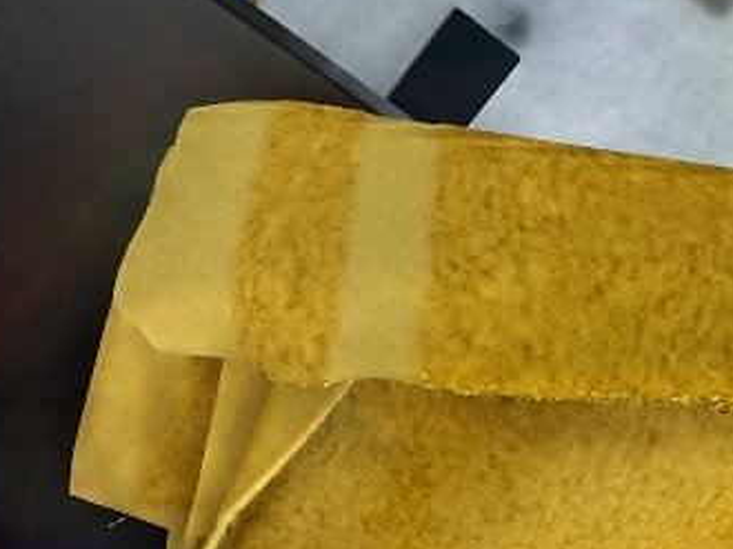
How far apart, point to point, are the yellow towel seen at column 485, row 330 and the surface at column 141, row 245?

5.7 centimeters

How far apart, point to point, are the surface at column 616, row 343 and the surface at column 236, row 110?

7.4 centimeters

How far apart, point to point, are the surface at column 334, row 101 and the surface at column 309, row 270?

5.1 centimeters

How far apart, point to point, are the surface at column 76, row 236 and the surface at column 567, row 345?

10.5 centimeters

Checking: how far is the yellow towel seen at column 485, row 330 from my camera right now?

15.6 centimeters

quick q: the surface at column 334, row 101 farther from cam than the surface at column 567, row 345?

yes

